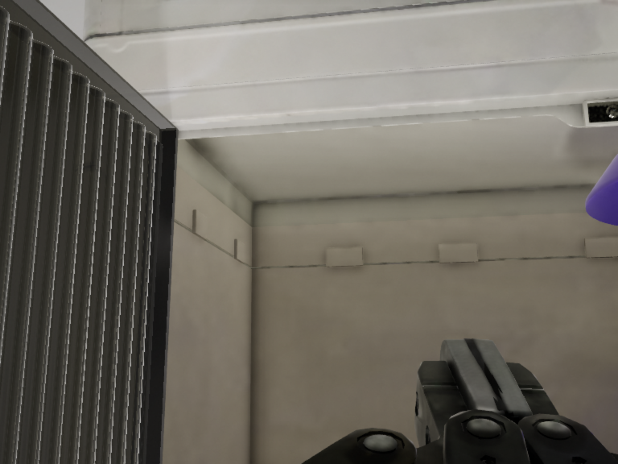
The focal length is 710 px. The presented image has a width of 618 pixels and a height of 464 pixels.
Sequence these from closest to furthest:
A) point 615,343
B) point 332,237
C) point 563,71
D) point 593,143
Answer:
point 563,71 < point 593,143 < point 615,343 < point 332,237

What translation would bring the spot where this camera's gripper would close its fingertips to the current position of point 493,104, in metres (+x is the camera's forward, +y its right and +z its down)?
(0.133, 0.042, -0.087)

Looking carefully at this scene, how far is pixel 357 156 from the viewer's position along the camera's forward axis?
1.597ft

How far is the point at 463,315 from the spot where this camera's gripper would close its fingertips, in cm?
40.2

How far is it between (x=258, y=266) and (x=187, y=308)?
161 mm

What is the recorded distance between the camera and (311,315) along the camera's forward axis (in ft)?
1.891

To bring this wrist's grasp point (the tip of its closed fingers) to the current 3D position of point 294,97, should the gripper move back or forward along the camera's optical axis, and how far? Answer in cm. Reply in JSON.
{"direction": "forward", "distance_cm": 14.3}

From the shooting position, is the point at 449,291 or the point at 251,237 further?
the point at 251,237

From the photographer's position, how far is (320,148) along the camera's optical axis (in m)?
0.470

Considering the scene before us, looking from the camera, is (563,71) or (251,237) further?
(251,237)

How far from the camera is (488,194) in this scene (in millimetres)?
570

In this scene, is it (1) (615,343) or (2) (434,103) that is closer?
(2) (434,103)

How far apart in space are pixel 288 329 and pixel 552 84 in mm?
341

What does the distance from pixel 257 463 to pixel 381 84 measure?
1.190 feet

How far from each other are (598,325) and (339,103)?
0.334m

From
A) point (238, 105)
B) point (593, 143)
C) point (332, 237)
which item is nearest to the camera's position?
point (238, 105)

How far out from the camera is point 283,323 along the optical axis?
57.9 centimetres

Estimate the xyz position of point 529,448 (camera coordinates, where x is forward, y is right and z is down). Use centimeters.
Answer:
(11.3, 3.5, 3.4)

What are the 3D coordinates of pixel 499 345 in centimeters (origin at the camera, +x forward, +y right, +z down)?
(54.5, 14.5, 8.6)

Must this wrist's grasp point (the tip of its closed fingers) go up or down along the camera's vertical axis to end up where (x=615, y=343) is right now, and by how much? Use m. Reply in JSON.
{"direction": "down", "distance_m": 0.048}

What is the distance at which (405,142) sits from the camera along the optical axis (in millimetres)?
459

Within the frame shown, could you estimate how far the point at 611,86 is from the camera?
0.283m

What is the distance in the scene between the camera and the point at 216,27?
32.0 centimetres

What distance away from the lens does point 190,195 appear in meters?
0.452

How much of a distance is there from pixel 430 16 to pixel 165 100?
12.1 cm

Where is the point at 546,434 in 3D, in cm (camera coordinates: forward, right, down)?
(11.6, 3.9, 3.3)

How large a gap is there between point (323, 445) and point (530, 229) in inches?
9.17
